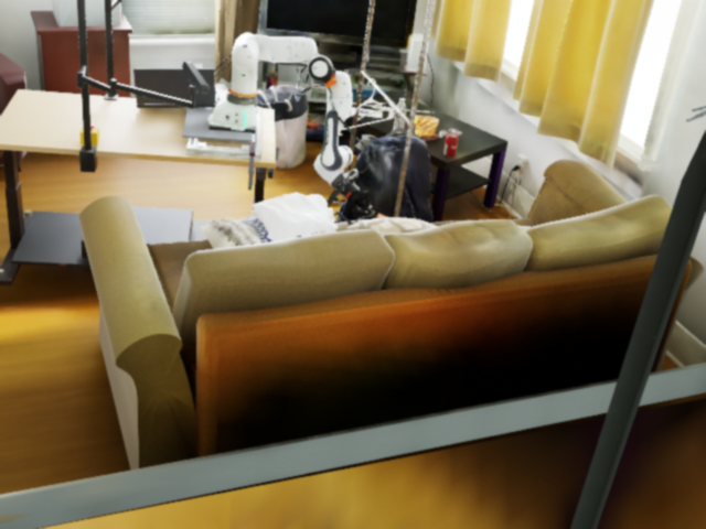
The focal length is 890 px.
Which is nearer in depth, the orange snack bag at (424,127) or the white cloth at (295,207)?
the white cloth
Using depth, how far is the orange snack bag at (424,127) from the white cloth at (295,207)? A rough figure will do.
155 cm
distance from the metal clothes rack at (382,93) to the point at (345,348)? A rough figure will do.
170 cm
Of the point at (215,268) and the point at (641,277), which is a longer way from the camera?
the point at (641,277)
